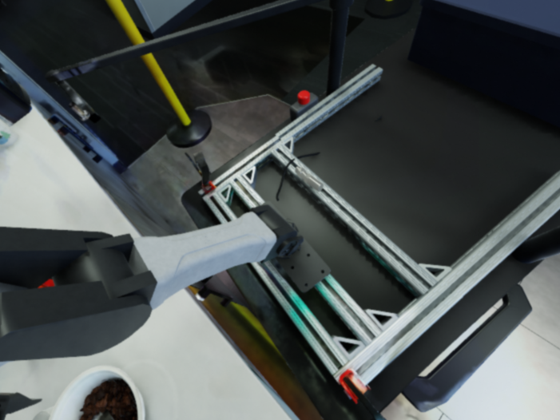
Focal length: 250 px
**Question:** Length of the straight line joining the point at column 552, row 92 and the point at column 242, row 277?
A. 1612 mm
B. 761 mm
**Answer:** B

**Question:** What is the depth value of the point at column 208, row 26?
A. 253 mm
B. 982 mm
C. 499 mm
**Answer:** C

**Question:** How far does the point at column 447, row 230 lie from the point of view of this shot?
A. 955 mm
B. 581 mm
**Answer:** B

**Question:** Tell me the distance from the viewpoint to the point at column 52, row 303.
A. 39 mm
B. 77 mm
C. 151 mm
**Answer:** C

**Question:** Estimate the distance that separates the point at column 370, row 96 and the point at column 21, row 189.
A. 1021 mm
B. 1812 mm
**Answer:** A

